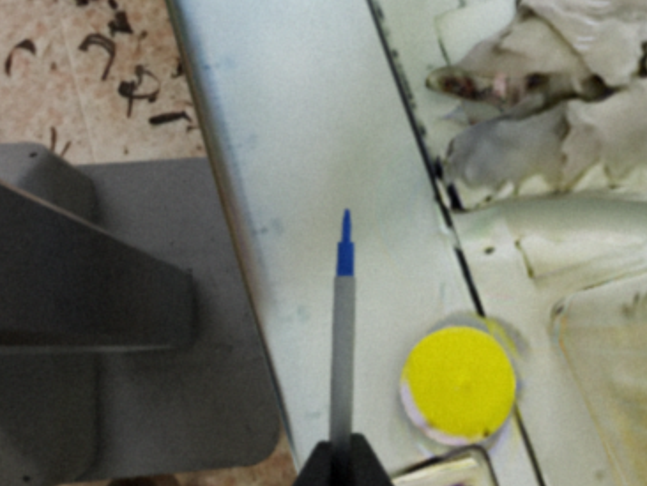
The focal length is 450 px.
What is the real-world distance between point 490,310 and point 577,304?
41 millimetres

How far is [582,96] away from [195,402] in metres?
0.654

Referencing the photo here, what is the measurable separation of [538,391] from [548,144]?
0.125 metres

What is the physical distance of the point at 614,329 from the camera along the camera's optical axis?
0.171 metres

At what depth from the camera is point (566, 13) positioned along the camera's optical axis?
231 mm

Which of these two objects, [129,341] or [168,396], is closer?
[129,341]

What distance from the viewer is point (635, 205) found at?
0.232 meters

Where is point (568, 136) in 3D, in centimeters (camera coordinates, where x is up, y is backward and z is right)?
(5.2, -22.0, 12.2)

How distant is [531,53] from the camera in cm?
22.7

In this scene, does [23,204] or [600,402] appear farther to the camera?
[23,204]

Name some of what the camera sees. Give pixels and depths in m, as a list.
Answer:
- grey rag (646, 50): 0.223 m
- yellow round lid (455, 409): 0.201 m

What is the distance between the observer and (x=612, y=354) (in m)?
0.177

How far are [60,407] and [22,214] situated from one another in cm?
37.2

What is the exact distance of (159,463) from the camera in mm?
673

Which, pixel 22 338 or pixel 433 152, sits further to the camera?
pixel 22 338

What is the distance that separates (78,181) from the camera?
2.390ft

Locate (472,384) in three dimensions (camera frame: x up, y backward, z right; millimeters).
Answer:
(-67, -203, 71)

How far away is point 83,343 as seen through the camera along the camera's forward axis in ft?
1.417
